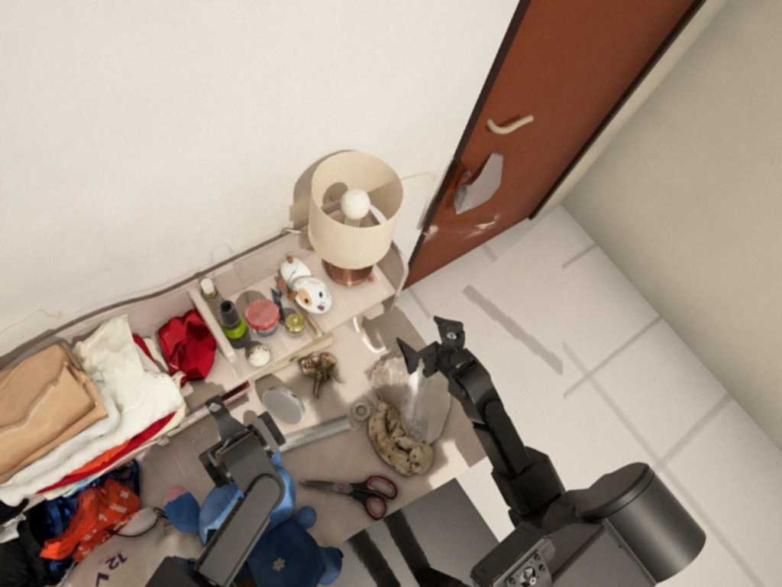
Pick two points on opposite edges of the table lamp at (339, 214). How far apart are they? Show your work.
Real size ≈ 16.3 cm
Opposite edges: (309, 206), (394, 230)
Size in the image = √((394 − 309)² + (230 − 206)²) = 88 px
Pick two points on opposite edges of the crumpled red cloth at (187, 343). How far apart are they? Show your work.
Real size ≈ 14.0 cm
Opposite edges: (176, 316), (202, 379)
Size in the image = √((202 − 176)² + (379 − 316)²) = 68 px
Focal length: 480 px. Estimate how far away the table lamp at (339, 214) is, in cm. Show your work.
Distance from the camera = focal length × real size / size in the image = 480 × 16.3 / 88 = 88.9 cm
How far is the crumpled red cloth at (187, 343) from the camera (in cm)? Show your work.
Distance from the camera = focal length × real size / size in the image = 480 × 14.0 / 68 = 98.8 cm
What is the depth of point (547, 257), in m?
2.318
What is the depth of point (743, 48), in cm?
152.2
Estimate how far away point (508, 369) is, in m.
2.043
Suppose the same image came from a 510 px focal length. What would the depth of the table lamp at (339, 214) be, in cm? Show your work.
Distance from the camera = focal length × real size / size in the image = 510 × 16.3 / 88 = 94.5 cm
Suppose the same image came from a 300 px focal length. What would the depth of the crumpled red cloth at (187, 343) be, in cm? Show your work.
Distance from the camera = focal length × real size / size in the image = 300 × 14.0 / 68 = 61.8 cm
